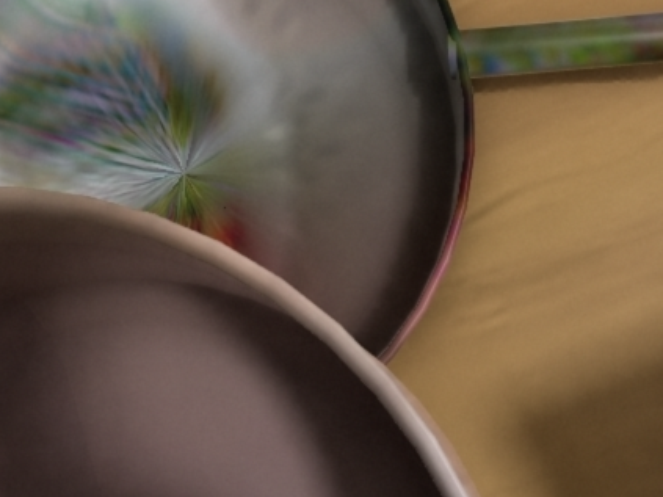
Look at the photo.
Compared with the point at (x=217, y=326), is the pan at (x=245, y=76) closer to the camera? no
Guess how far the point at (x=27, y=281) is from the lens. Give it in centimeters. 27 centimeters
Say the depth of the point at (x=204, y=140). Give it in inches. 15 inches
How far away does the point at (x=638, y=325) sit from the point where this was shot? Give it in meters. 0.35 meters
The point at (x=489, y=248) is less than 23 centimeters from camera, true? no
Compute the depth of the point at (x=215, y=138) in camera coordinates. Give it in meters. 0.39 meters
